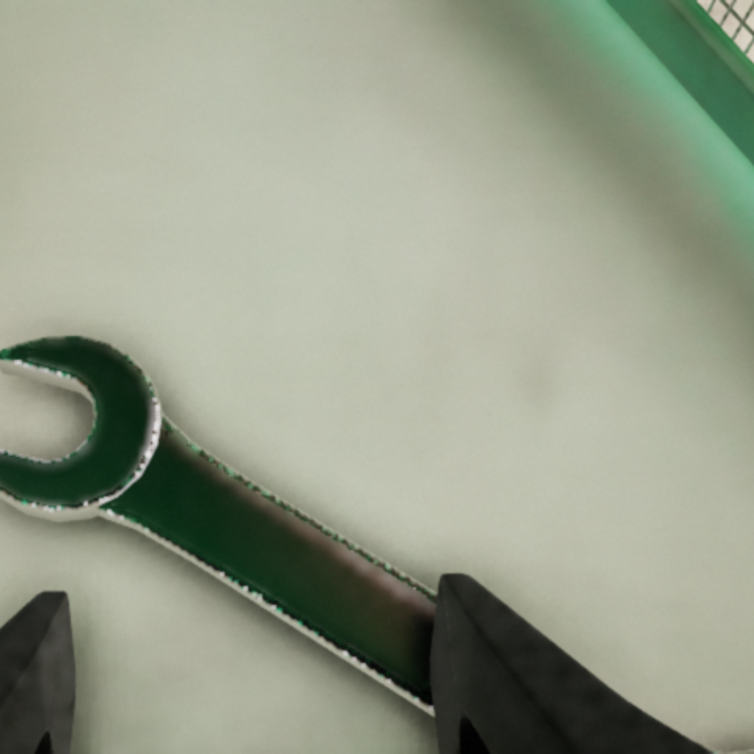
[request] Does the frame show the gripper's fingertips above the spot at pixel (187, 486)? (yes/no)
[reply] no
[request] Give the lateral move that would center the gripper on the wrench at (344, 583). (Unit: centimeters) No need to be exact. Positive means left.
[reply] -1
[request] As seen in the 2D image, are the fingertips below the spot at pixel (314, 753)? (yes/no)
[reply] no
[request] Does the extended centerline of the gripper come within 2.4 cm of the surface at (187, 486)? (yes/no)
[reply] yes
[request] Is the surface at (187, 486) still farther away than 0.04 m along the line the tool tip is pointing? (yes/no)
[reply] no
